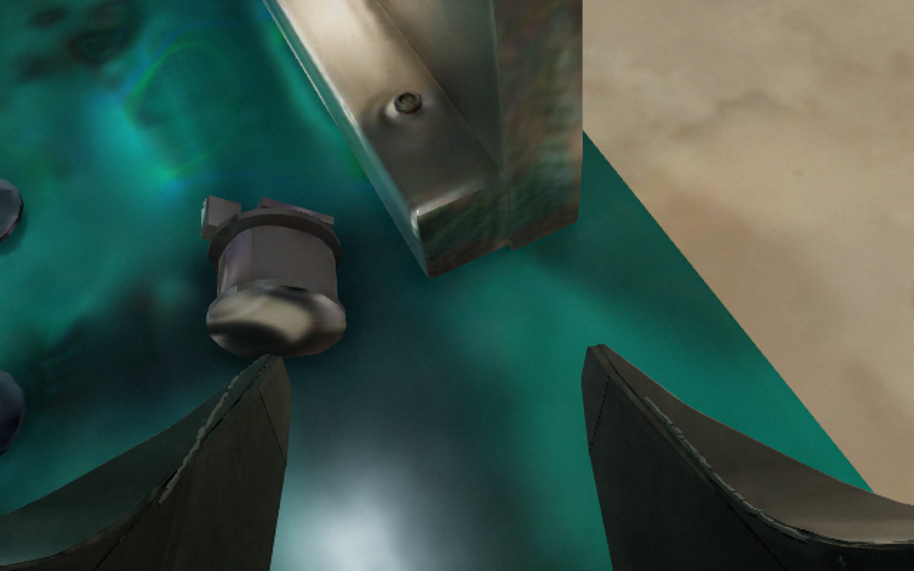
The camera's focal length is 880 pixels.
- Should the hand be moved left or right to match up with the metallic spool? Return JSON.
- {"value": "left"}
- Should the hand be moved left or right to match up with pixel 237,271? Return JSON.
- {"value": "left"}
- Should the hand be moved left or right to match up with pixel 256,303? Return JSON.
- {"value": "left"}
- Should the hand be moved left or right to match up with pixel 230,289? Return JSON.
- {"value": "left"}
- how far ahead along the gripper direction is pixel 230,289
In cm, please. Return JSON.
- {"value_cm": 4.1}
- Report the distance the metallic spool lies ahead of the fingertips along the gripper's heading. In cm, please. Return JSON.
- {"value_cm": 4.7}
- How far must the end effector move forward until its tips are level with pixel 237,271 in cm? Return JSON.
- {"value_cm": 4.7}
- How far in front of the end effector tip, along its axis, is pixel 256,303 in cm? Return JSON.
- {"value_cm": 4.0}
